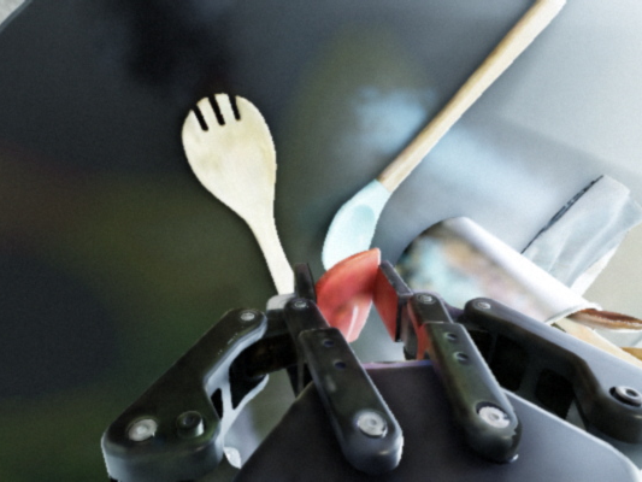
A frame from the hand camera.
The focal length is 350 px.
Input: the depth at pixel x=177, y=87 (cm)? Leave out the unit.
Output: 22.6
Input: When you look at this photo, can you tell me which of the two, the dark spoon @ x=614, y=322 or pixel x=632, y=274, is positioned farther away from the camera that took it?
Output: pixel x=632, y=274
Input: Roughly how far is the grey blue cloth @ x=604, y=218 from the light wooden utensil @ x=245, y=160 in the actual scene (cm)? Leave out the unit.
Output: 54.2
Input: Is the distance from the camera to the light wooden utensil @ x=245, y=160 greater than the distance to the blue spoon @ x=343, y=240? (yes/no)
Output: no
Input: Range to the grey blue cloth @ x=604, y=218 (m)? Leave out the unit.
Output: 0.535
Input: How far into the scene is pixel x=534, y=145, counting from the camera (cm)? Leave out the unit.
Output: 41.4
